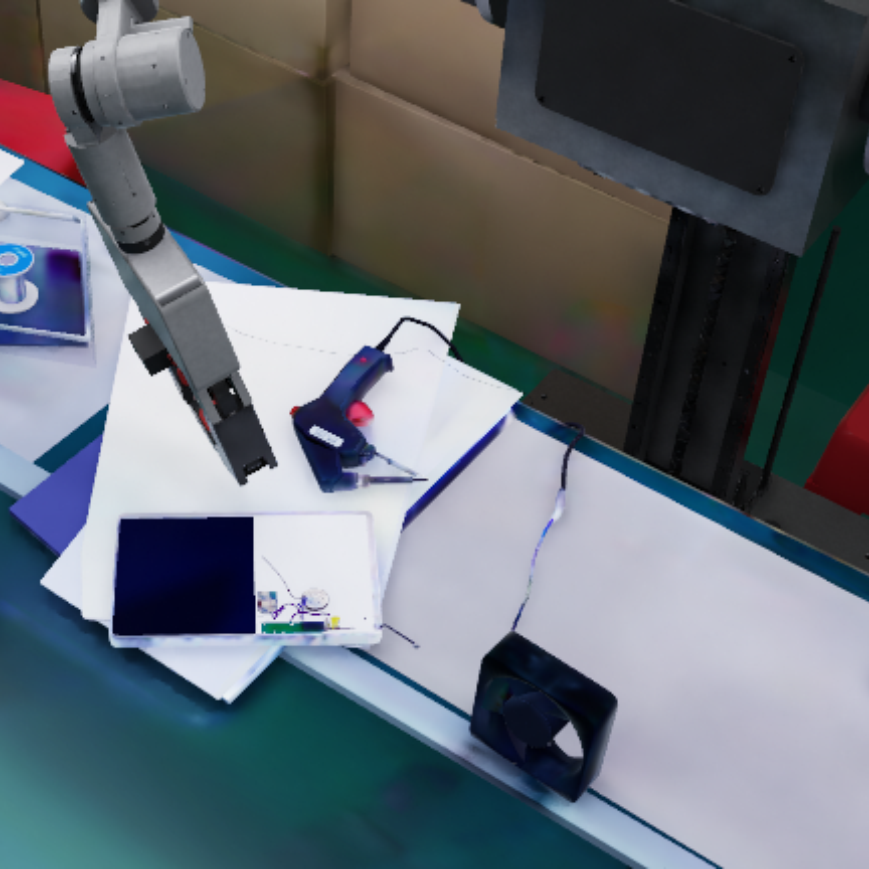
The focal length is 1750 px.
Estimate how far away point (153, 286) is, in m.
1.437
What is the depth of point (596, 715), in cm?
143.6
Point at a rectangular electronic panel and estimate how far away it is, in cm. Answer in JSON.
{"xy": [222, 566], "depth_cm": 165.3}
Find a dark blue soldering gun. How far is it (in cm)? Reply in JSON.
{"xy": [332, 427], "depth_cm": 176.7}
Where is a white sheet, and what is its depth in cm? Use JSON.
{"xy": [473, 401], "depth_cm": 184.6}
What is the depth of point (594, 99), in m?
1.559
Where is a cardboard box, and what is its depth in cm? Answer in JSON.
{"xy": [417, 169], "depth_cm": 297.5}
